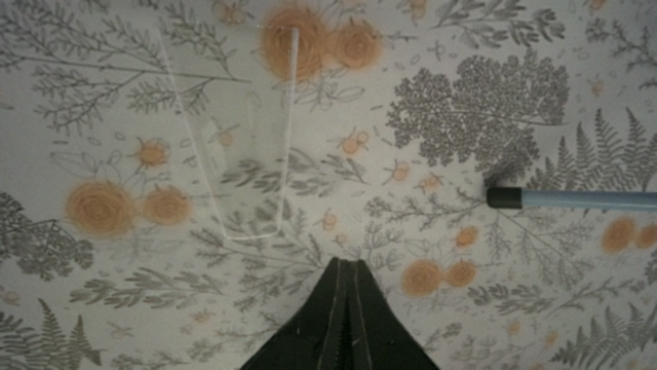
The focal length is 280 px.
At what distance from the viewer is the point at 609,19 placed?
216mm

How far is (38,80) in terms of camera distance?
0.164 metres

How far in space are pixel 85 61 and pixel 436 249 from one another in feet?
0.939

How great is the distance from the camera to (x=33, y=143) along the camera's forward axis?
173mm

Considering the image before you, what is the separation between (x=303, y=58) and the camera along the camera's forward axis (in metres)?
0.186

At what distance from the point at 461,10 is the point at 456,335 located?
0.292 meters

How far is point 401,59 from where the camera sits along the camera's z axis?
0.197 meters

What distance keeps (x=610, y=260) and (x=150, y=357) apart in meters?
0.451

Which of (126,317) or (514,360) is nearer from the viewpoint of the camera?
(126,317)

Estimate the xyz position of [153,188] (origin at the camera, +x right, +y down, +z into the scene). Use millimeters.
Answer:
(-121, 2, 193)

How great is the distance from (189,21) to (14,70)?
102 millimetres

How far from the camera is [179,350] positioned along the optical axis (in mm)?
234

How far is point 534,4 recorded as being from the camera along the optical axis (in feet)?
0.664

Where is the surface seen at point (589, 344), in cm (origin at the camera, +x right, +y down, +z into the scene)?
(30.7, 18.7, 32.8)

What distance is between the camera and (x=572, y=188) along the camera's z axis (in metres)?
0.257

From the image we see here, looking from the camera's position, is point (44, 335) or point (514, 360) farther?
point (514, 360)

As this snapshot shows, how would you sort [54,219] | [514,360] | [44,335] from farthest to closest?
[514,360] → [44,335] → [54,219]
